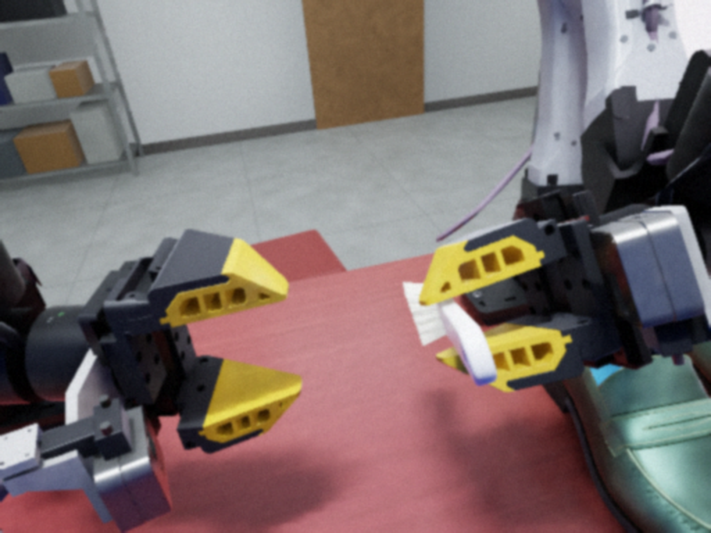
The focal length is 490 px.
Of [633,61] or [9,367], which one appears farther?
[633,61]

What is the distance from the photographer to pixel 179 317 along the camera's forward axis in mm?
250

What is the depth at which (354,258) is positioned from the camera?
7.048 ft

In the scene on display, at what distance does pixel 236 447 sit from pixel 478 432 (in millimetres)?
226

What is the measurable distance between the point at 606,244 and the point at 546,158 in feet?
1.053

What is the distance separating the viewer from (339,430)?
1.533ft

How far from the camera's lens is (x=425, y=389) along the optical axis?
50.3 centimetres

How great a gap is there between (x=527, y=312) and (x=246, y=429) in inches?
15.37

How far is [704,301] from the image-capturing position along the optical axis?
0.637 feet

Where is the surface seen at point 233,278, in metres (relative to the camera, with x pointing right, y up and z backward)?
(-0.062, -0.006, -0.250)

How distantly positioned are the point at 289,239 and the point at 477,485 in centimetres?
104.4

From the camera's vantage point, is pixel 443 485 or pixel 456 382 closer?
pixel 443 485

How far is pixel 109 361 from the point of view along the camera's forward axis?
0.259 meters

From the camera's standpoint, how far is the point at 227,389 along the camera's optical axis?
31.7 cm

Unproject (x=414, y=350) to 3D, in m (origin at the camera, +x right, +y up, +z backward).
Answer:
(0.067, -0.095, -0.553)

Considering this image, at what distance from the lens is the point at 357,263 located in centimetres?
211.8

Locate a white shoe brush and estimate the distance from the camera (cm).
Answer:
(456, 325), 20.1 cm

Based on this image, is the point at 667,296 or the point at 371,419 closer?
the point at 667,296
